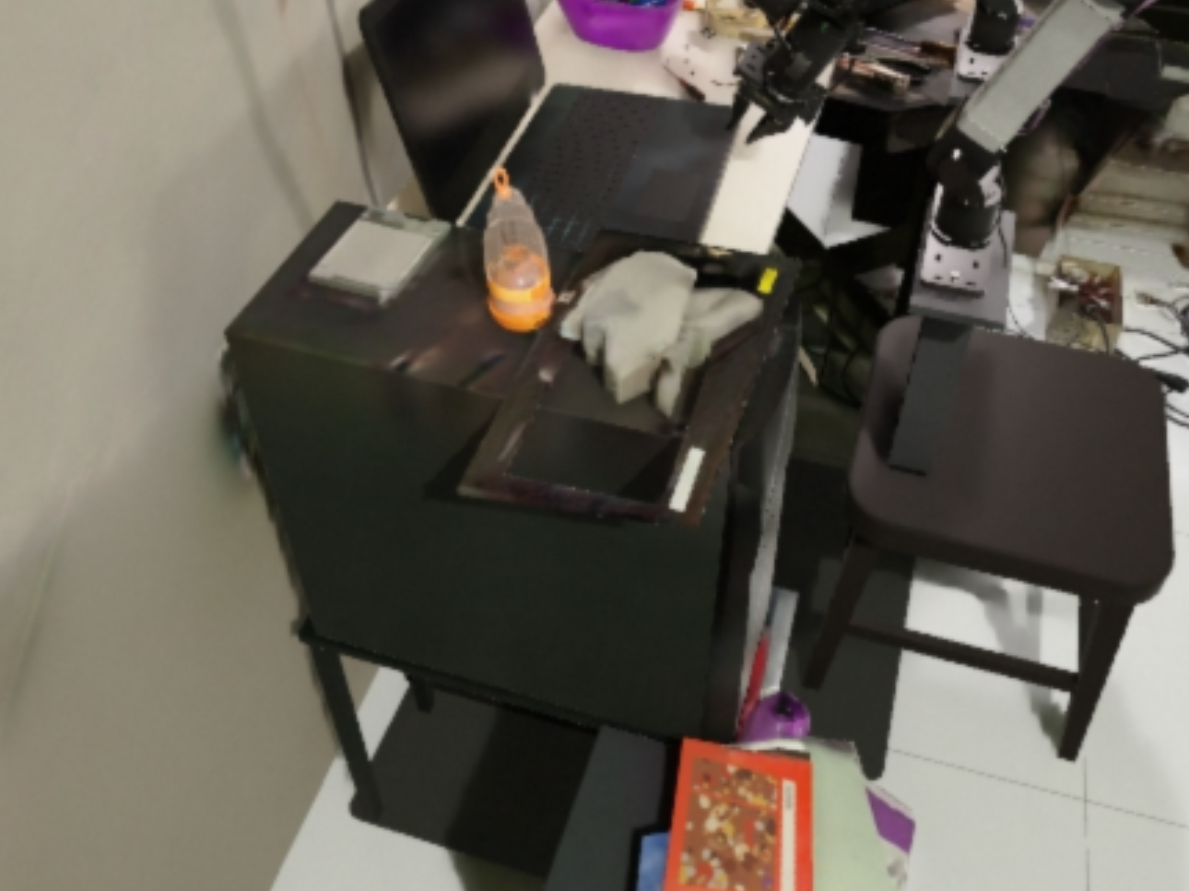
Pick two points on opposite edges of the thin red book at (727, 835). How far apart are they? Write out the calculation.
Actual size ≈ 13.3 cm
Edge pixels: (672, 828), (812, 847)
Size in pixels = √((812 − 672)² + (847 − 828)²) = 141 px
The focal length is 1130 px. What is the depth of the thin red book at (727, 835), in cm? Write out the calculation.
Depth = focal length × actual size ÷ size in pixels = 1130 × 13.3 ÷ 141 = 106.6 cm
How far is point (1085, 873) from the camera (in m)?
1.556
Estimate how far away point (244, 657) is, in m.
1.304
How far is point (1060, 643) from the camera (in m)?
1.824
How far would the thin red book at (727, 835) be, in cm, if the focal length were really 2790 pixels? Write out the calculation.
Depth = focal length × actual size ÷ size in pixels = 2790 × 13.3 ÷ 141 = 263.2 cm
